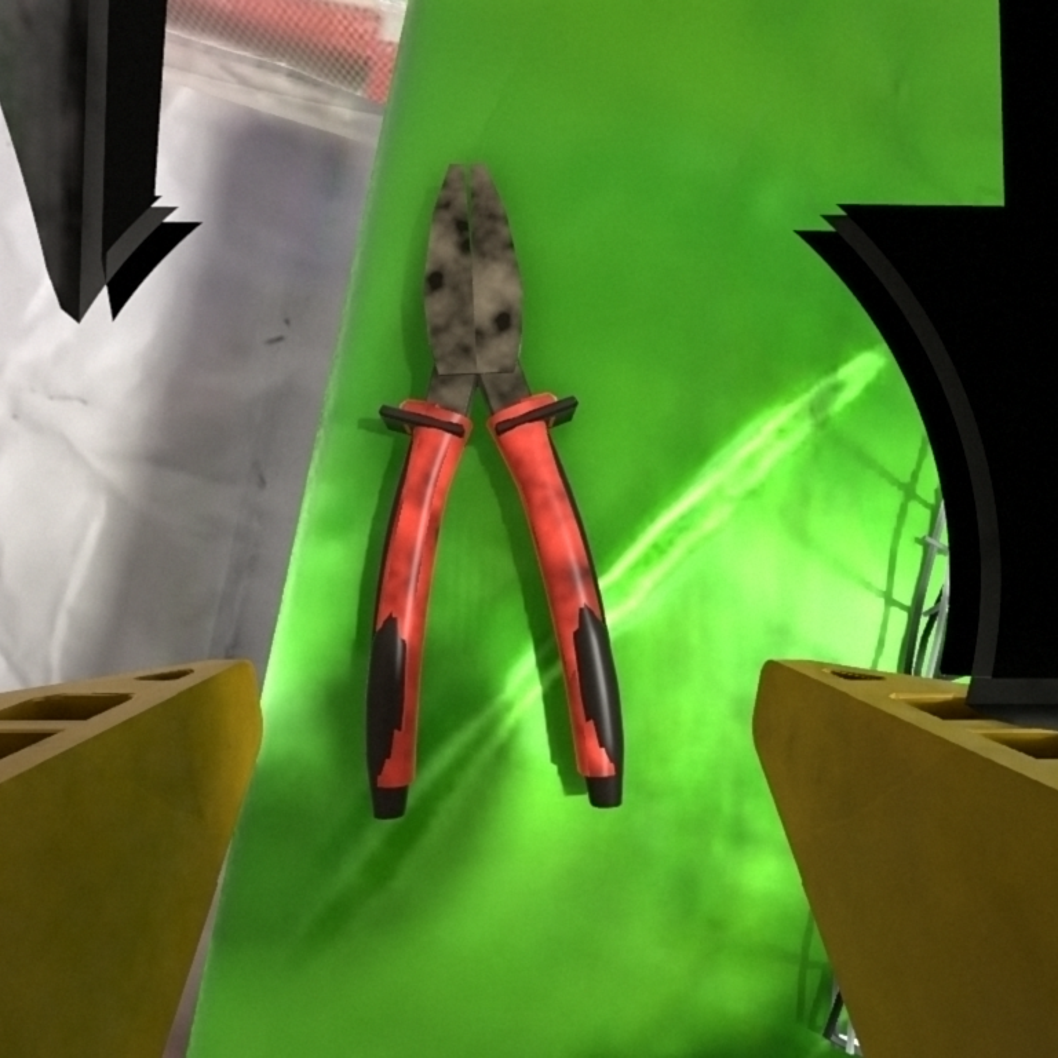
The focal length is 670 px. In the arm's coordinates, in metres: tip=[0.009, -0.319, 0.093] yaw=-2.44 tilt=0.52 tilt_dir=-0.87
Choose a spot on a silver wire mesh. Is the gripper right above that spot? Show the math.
Silver wire mesh: at (940, 609)
Going straight down, the gripper lands at: (501, 659)
Gap right in the picture ~ 0.111 m
Gap up in the picture ~ 0.014 m
Picture right, in the arm's axes = (cos(yaw), sin(yaw)) = (cos(-2.44), sin(-2.44)) = (-0.764, -0.645)
Picture up, in the arm's axes = (-sin(yaw), cos(yaw)) = (0.645, -0.764)
Move = gap right * picture right + gap up * picture up = 0.111 * (-0.764, -0.645) + 0.014 * (0.645, -0.764) = (-0.076, -0.082) m
Goal = tip + move = (0.009, -0.319) + (-0.076, -0.082) = (-0.067, -0.401) m
Distance to move = sqrt((-0.076)**2 + (-0.082)**2) = 0.112 m
Lined up (within 0.02 m)? 0.112 >= 0.02, so no
